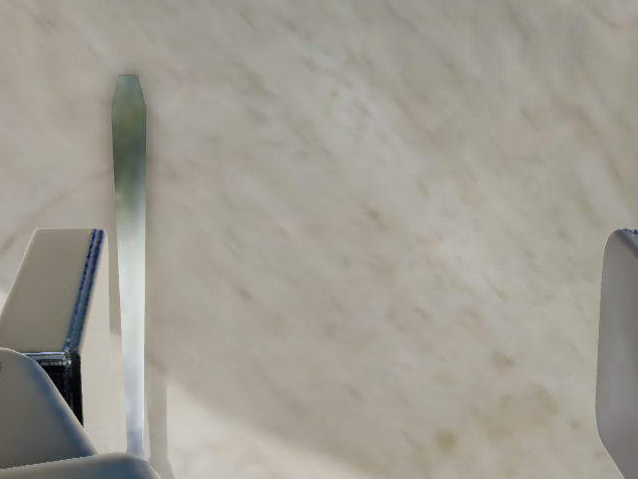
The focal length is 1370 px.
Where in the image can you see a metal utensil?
[131,137]

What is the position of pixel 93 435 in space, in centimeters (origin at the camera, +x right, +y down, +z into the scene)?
(-1.8, 1.5, 10.7)

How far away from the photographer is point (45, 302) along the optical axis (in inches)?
4.16

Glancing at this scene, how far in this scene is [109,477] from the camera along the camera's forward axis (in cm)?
6.4

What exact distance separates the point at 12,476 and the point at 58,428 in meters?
0.01

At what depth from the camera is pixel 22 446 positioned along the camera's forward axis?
0.08 meters

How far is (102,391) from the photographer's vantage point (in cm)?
12.1

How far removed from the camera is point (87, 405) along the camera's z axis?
10.1cm

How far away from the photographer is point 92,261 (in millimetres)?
117

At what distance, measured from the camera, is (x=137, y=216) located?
12.25 inches

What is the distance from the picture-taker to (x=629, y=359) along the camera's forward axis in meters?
0.13

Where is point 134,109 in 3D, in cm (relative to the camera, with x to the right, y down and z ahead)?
(-4.1, -2.9, 30.2)
